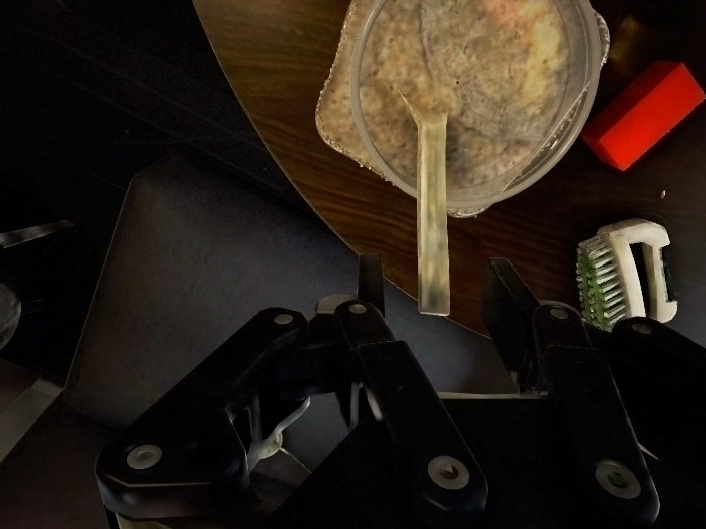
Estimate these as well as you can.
<question>Current distance from fingertips to the red block? Report lengths in inches.</question>
<answer>Approximately 8.4 inches.</answer>
<question>Figure out whether point (316, 10) lies left or right of the hand.</question>
<answer>Left.</answer>
<question>Figure out if the end effector must move up or down in its own image frame to point at the translucent spoon.</question>
<answer>Up.</answer>
<question>What is the remaining forward travel for the fingers to reach the translucent spoon? Report lengths in inches.</question>
<answer>Approximately 0.6 inches.</answer>
